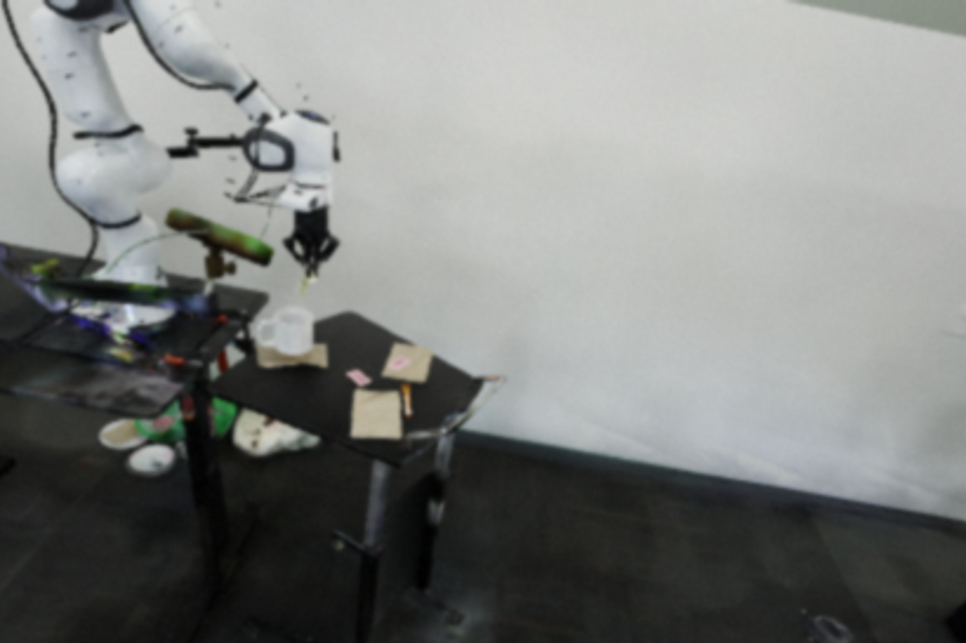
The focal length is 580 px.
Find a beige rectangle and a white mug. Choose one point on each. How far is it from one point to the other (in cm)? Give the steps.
Beige rectangle: at (368, 418), depth: about 127.6 cm
White mug: at (295, 342), depth: about 136.0 cm
Difference across the image: about 25.3 cm
Depth difference = 136.0 - 127.6 = 8.4 cm
Distance = sqrt(difference across the image^2 + depth difference^2) = sqrt(25.3^2 + 8.4^2) = 26.7 cm
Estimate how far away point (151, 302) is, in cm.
85.4
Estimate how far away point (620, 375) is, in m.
2.456
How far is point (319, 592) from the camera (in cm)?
200.7
